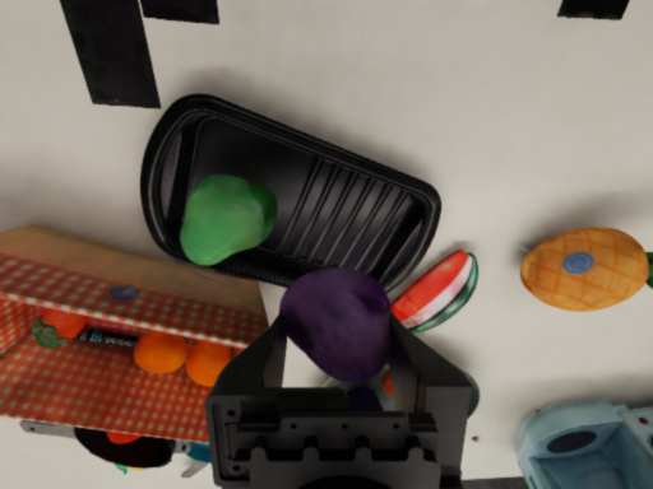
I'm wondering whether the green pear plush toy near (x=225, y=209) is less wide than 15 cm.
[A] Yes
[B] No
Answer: [A]
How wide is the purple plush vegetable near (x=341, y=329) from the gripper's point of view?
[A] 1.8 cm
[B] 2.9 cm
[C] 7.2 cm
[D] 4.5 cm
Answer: [C]
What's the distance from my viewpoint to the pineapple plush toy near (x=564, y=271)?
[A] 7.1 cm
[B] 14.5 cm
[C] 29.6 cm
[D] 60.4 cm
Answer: [C]
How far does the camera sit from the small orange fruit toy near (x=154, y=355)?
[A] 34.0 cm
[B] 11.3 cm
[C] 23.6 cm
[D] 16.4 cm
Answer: [A]
